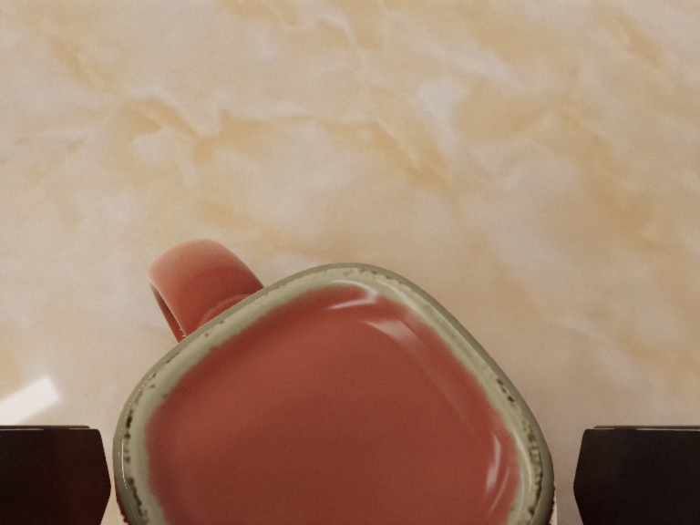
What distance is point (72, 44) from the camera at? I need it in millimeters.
I'd say 244mm.
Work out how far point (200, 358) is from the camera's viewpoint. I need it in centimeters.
Depth: 9.5cm.
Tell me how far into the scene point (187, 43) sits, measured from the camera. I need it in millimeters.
243mm or so.
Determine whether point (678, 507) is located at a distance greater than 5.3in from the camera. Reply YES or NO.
NO.
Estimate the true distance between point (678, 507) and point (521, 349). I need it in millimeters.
~114mm
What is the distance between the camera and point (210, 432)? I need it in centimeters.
9.3cm.
